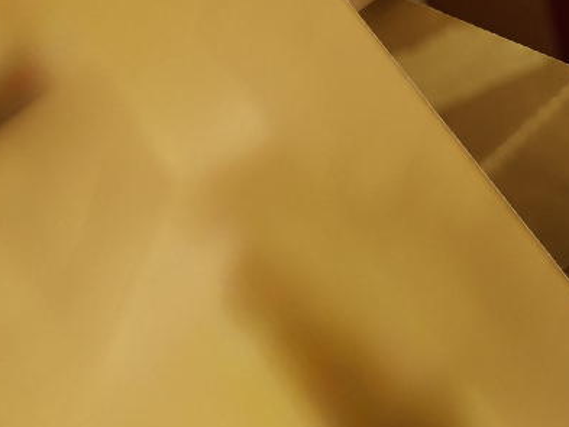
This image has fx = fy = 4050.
Operator: Give the depth of point <183, 245> relative to the camera.
Robot: 93.2 centimetres.
Operator: If you stretched a string from point <459, 348> straight to point <122, 329>, how long would it be?
Robot: 7.8 centimetres.
Operator: What's the depth of point <122, 329> in this frame?
Robot: 92.7 centimetres.
